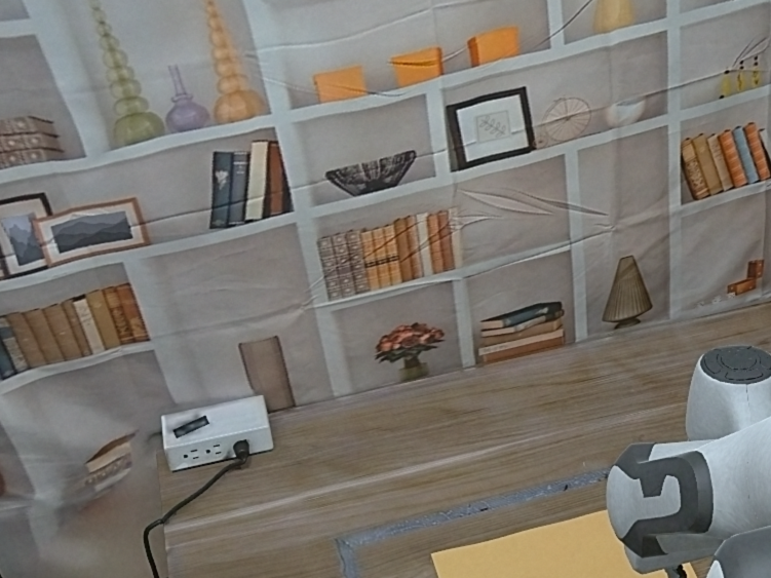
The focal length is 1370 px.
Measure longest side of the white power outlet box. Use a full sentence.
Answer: The span of the white power outlet box along its longest direction is 0.14m.
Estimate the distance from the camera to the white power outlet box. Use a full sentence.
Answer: Along the camera's viewing axis, the white power outlet box is 1.83m out.
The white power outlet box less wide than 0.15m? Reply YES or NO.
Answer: YES
